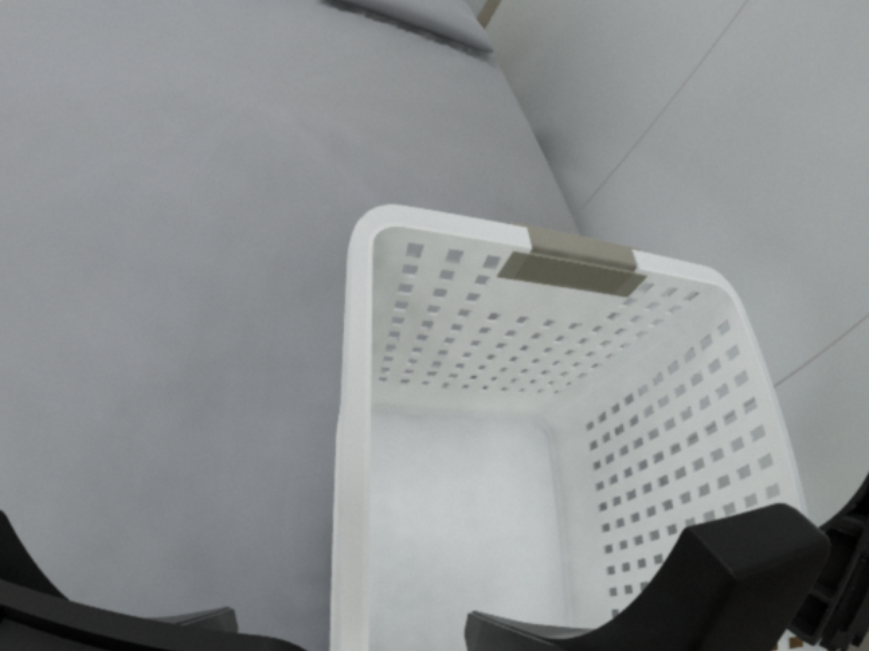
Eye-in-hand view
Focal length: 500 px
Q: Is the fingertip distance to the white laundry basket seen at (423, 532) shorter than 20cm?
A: no
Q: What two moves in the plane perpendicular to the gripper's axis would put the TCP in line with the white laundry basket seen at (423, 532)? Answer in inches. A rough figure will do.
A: Move the gripper 2in to the right and 6in down.
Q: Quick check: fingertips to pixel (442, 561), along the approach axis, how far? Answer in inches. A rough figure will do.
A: 8in ahead.
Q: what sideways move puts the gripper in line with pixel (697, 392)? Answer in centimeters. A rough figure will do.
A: That's 23cm to the right.
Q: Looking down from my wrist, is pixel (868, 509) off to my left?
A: no
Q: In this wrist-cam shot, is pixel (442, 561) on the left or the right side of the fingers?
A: Right.
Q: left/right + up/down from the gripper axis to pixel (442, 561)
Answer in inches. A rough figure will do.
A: The in-plane displacement from the gripper axis to pixel (442, 561) amounts to 3in to the right and 7in down.
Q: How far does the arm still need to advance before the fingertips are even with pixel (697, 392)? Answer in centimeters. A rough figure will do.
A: 16cm more.
